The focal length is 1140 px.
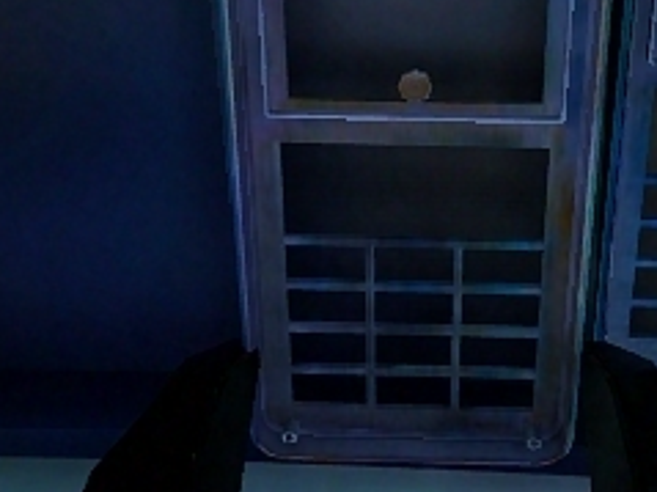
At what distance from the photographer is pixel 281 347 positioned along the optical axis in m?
0.197

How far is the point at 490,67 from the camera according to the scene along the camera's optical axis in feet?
0.634

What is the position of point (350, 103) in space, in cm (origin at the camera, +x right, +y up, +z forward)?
(0.3, 2.2, 17.4)

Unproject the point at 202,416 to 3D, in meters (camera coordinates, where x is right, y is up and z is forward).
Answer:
(-0.017, -0.023, 0.159)

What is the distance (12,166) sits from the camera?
21.2 cm

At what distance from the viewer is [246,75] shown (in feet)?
0.568

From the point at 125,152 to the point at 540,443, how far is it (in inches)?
3.54

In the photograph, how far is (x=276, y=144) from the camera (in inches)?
7.03

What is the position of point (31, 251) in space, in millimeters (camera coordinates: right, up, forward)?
(-55, -1, 221)

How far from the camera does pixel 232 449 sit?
17.6 centimetres

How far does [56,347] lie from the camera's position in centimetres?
23.1

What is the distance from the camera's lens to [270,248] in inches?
7.40

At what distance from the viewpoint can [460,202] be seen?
0.207m
